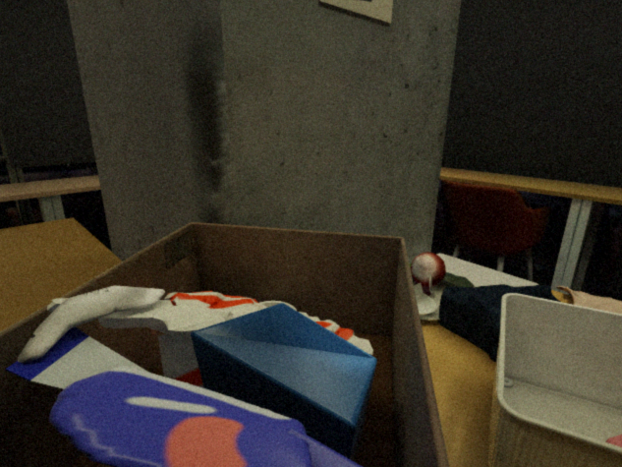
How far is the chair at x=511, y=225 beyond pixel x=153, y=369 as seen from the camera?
163.3 cm

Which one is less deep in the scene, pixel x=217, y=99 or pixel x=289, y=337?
pixel x=289, y=337

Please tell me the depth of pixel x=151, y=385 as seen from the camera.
25.0 cm

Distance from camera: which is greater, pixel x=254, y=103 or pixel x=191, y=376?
pixel x=254, y=103

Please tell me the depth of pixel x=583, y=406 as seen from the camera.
58.0 cm

